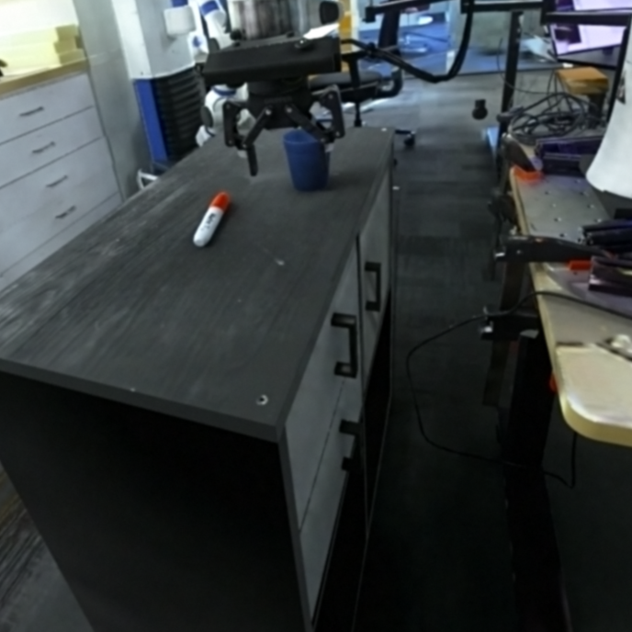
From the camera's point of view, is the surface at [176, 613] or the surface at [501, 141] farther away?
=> surface at [501, 141]
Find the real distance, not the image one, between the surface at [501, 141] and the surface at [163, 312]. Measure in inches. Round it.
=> 24
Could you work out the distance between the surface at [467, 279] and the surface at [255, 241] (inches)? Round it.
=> 55
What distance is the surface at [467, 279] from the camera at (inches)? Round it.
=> 72
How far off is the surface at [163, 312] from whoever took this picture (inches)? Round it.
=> 19
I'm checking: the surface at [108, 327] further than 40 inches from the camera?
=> no
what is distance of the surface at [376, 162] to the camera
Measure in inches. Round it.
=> 31
